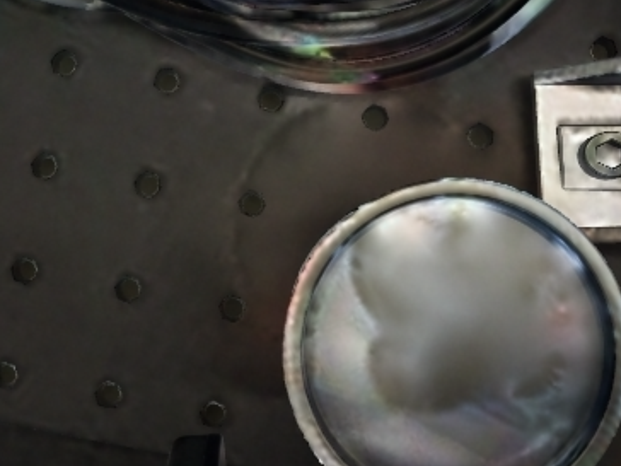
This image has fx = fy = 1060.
Estimate depth: the spot at pixel (29, 186). In cm, please.
=> Around 25.2 centimetres
Where along the depth axis is the spot at pixel (609, 256), counting from the camera? In cm, please.
=> Around 25.3 centimetres
The spot at pixel (575, 453) and the spot at pixel (272, 391): which is further from the camera?
=> The spot at pixel (272, 391)
Can you tell how far the spot at pixel (350, 229) is from the camera? In cm, please.
=> Around 19.7 centimetres
need distance the spot at pixel (350, 229) to the spot at pixel (29, 186)
In cm, please.
=> Around 9.3 centimetres
Guess how far the spot at pixel (219, 381) is from the lens. In cm, please.
=> Around 25.2 centimetres
The spot at pixel (316, 215) is how far from the camera? In cm, please.
=> Around 25.3 centimetres
